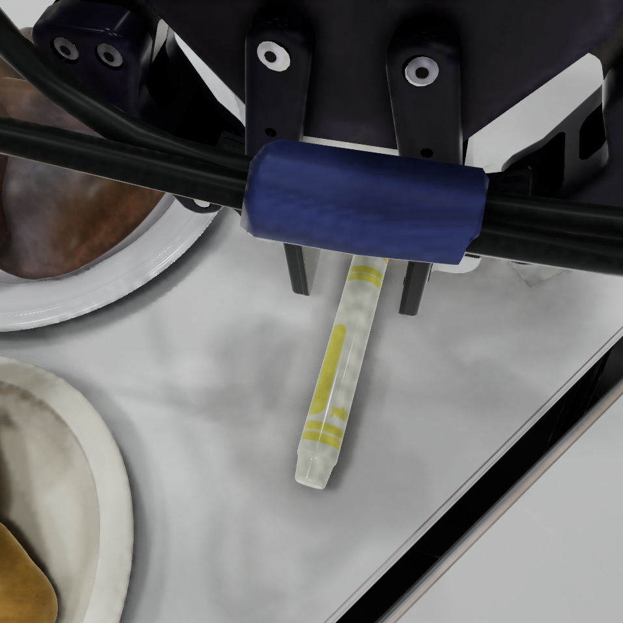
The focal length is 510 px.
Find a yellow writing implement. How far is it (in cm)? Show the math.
Position in the image: (333, 405)
Edge pixels: (321, 366), (358, 375)
Size in pixels = √((358 − 321)² + (375 − 366)²) = 38 px
Real size ≈ 1.4 cm
Depth = focal length × real size ÷ size in pixels = 510 × 1.4 ÷ 38 = 18.8 cm
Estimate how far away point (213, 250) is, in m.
0.231
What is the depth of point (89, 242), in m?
0.216
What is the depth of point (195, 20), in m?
0.095
